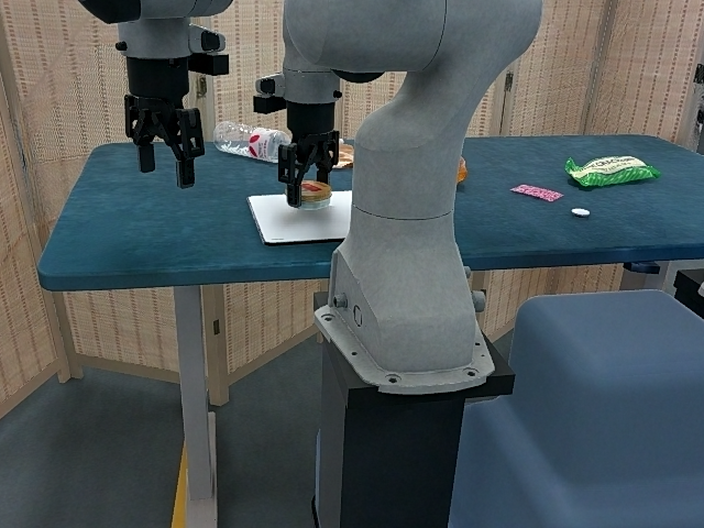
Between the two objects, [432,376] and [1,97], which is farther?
[1,97]

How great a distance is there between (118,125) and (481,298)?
119.3 centimetres

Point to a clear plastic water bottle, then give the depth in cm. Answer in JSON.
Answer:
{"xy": [265, 149], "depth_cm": 137.3}

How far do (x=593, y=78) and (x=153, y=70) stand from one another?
5.421 ft

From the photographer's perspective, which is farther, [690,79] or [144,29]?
[690,79]

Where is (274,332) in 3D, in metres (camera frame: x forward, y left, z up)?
(1.957, 0.230, -0.204)

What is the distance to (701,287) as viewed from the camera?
2.831 feet

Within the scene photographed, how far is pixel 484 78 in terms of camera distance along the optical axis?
638 millimetres

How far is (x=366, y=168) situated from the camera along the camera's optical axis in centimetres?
66.7

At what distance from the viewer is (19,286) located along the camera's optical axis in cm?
170.1

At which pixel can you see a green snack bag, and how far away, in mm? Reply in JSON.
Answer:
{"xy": [616, 165], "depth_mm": 1335}

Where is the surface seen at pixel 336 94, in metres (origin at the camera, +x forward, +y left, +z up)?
(0.990, 0.024, 0.254)

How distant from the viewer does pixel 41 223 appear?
174.5 centimetres

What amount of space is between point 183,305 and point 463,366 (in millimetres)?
748

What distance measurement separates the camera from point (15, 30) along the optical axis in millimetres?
1554

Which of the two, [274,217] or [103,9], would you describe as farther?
[274,217]

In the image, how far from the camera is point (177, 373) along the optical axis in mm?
1832

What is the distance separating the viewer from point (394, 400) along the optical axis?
648mm

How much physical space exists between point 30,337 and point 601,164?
1.477 metres
